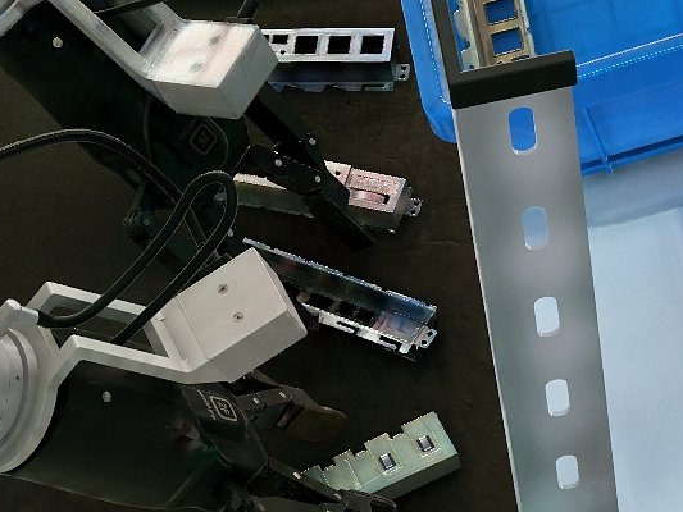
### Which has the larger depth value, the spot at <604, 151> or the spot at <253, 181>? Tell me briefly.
Looks like the spot at <253, 181>.

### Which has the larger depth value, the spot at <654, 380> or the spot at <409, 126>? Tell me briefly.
Looks like the spot at <409, 126>.

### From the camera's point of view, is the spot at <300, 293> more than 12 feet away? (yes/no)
No

